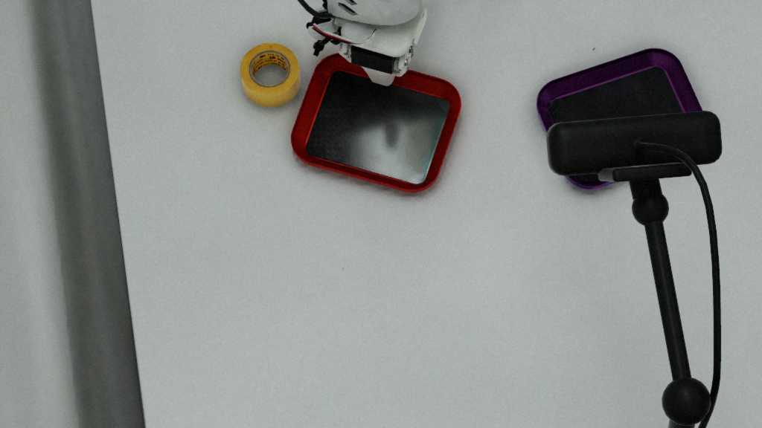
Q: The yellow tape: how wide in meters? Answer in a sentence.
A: My estimate is 0.04 meters.
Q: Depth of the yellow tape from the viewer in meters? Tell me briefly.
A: Depth: 1.85 meters.
